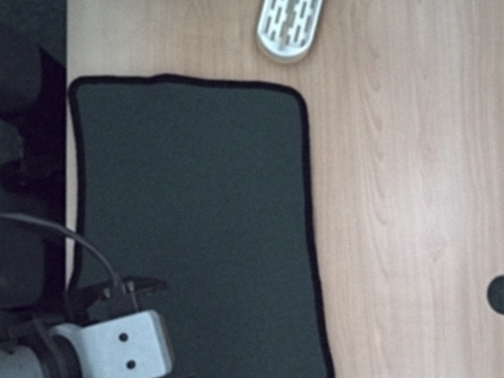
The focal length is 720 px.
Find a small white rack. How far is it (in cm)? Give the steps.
Location: (287, 43)
Edge pixels: (262, 8), (316, 22)
Size in the image = √((316 − 262)² + (22 − 8)²) = 56 px
Real size ≈ 6.6 cm
Distance from the camera = focal length × real size / size in the image = 720 × 6.6 / 56 = 84.9 cm
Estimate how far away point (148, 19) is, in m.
0.835
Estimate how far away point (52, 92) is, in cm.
89.5
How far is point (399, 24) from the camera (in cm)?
89.7
